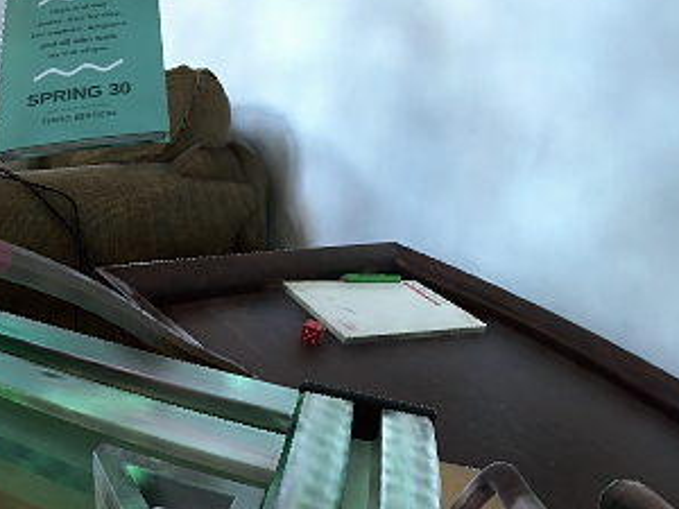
Operator: I'd like the distance from the camera to the teal book at [50, 93].
Robot: 0.378 meters.
Operator: I'd like the distance from the camera to the surface at [404, 57].
Robot: 0.704 meters.
Operator: I'd like the distance from the camera to the surface at [469, 288].
Robot: 0.601 meters.
Operator: I'd like the distance from the camera to the surface at [469, 234].
Robot: 0.663 meters.
Operator: I'd like the distance from the camera to the surface at [578, 168].
Robot: 0.555 meters.
Operator: I'd like the distance from the camera to the surface at [363, 197].
Robot: 0.782 meters.
Operator: The surface at [234, 351] — depth?
Robot: 0.359 meters.
